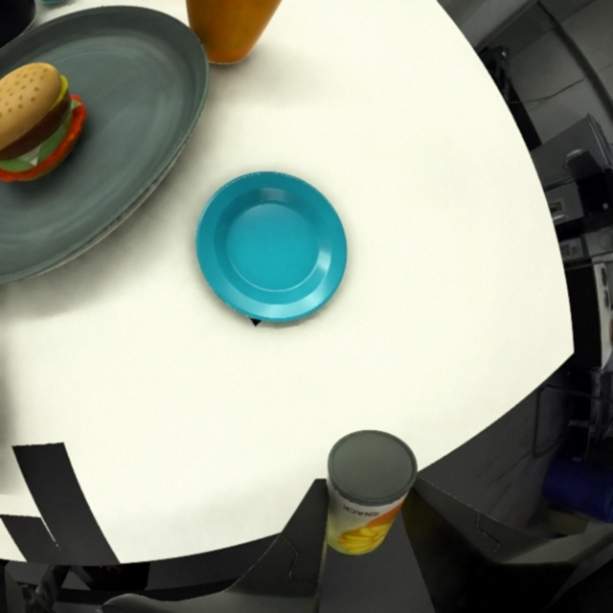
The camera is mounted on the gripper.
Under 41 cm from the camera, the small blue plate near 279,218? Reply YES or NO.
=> YES
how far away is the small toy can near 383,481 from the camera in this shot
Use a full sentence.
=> In this image, the depth of the small toy can near 383,481 is roughly 7.5 cm.
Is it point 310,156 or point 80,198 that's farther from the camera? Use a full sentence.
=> Of point 310,156 and point 80,198, the more distant from the viewpoint is point 310,156.
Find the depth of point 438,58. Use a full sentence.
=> In this image, the depth of point 438,58 is roughly 29.1 cm.
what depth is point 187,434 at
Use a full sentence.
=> The photo places point 187,434 at a depth of 16.5 cm.
